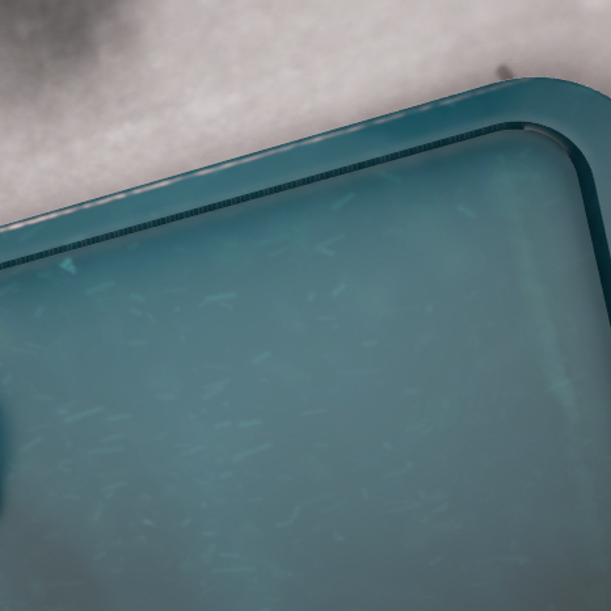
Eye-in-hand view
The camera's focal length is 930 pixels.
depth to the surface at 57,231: 0.202 metres
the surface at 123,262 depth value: 0.209 metres
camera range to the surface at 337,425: 0.220 metres
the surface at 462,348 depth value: 0.209 metres
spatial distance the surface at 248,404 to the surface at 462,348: 0.051 metres
